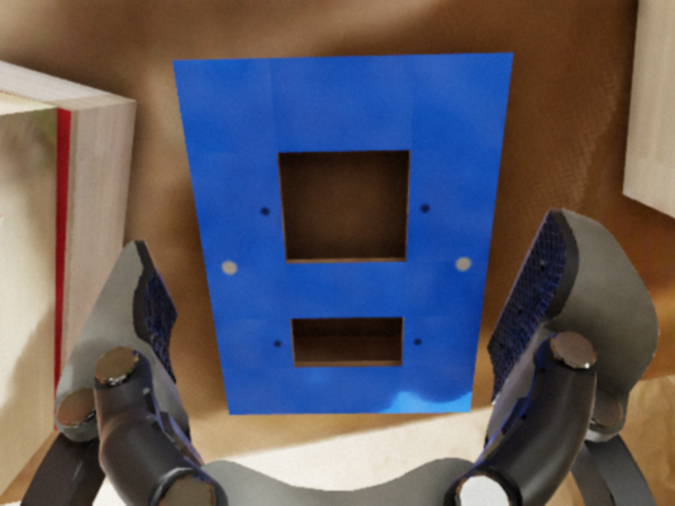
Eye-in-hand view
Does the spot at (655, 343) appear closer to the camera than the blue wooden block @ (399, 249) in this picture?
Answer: yes
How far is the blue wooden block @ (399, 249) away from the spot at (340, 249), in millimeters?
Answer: 22 millimeters
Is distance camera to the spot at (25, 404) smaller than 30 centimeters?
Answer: yes
